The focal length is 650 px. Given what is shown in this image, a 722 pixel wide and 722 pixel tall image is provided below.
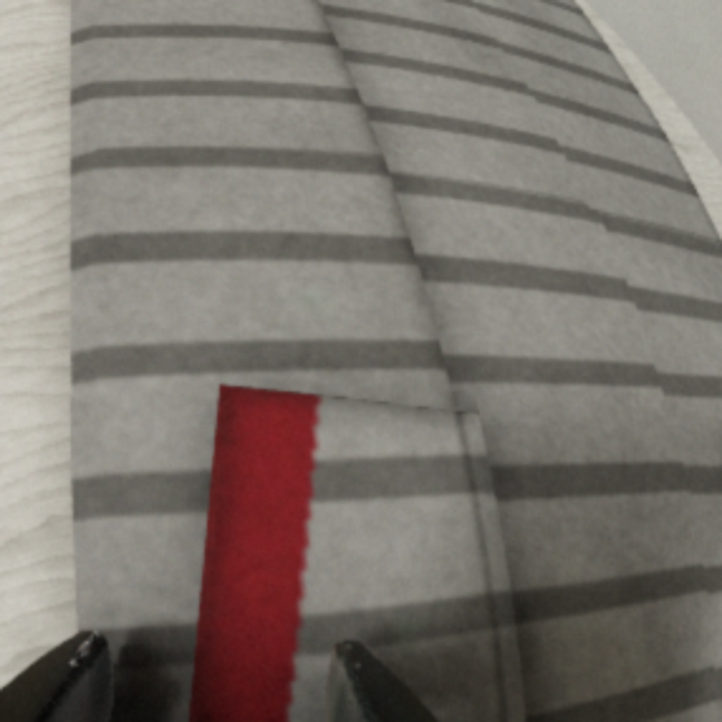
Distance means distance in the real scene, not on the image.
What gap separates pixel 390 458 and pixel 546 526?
42 millimetres

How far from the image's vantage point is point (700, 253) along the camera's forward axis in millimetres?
205

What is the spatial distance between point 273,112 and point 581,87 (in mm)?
134

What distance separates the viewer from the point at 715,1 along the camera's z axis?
0.30 metres

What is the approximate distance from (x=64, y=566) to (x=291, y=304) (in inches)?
2.64

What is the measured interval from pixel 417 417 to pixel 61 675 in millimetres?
79

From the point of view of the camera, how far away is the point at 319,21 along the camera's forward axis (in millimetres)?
182

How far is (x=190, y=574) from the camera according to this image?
100 millimetres

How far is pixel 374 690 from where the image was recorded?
0.235 feet

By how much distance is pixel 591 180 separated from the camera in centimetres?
19.7

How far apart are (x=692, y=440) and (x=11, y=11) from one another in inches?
9.06

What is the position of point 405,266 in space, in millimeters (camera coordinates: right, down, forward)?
(10, -21, 145)

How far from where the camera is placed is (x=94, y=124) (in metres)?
0.14

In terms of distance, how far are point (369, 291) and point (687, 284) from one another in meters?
0.12

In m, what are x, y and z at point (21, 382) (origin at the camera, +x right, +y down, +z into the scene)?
(-0.065, 0.002, 0.113)

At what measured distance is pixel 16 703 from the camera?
5.5 cm

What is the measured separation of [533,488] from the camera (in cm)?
13.7

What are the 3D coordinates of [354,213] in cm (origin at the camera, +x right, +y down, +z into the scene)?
(-0.1, -3.4, 14.7)

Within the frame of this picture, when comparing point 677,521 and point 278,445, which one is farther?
point 677,521
